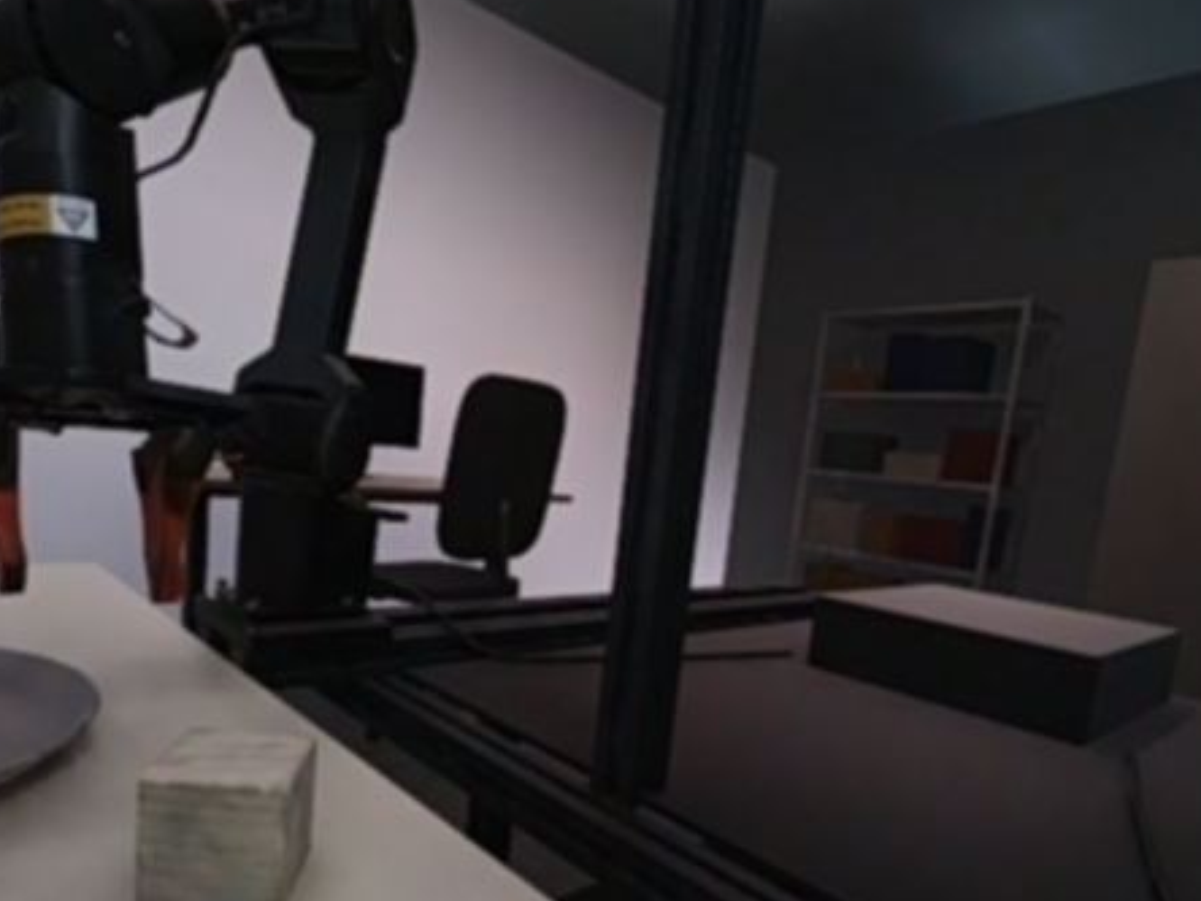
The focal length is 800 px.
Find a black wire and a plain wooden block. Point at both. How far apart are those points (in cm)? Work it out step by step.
Black wire: pixel (1148, 850), depth ≈ 40.8 cm
Plain wooden block: pixel (198, 861), depth ≈ 26.9 cm
Offset across the image ≈ 42.8 cm
Depth offset = 40.8 - 26.9 = 13.9 cm
Total distance = √(offset across the image² + depth offset²) = √(42.8² + 13.9²) = 45.0 cm
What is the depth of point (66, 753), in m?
0.39
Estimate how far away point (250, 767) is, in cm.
28.0
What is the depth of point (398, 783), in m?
2.13
